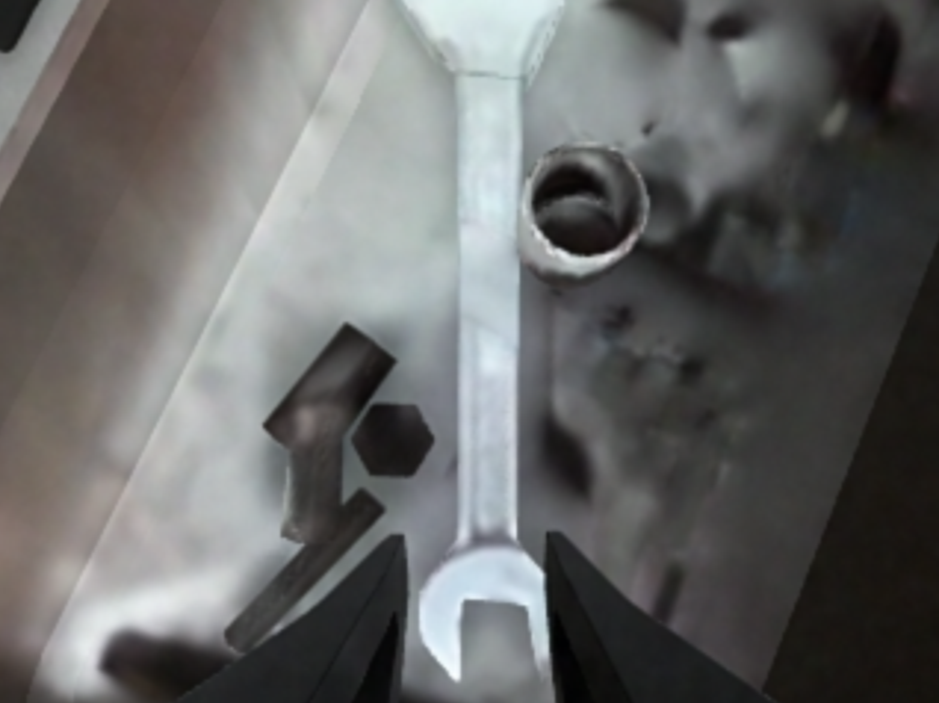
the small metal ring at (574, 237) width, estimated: 3.1cm
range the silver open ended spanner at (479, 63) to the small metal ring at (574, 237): 4.6cm
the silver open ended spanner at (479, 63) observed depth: 13.3cm
